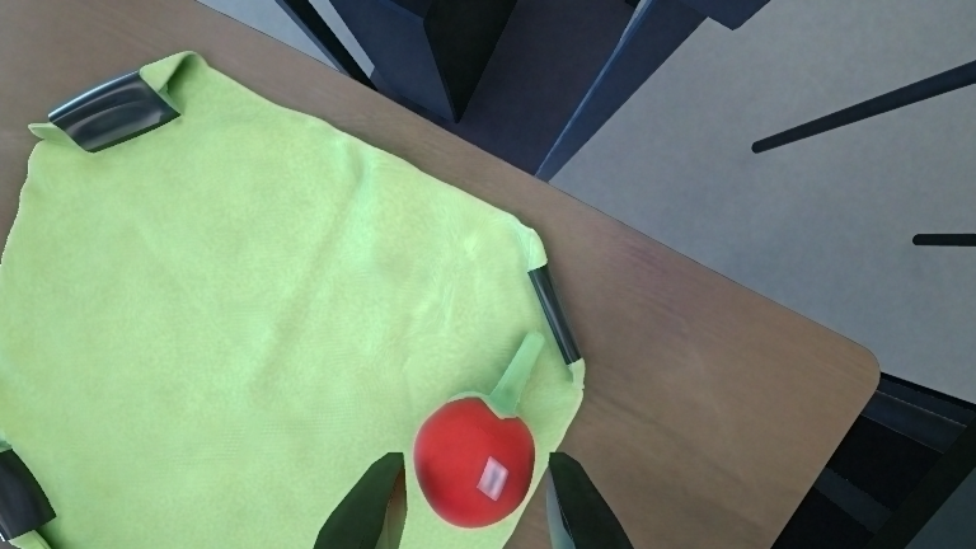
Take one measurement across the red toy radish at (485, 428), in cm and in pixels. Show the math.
Real size ≈ 4.7 cm
Opposite edges: (423, 423), (530, 432)
Apparent size = sqrt((530 - 423)^2 + (432 - 423)^2) = 107 px
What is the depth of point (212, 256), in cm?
15.9
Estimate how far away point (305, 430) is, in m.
0.169
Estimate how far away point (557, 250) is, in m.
0.158
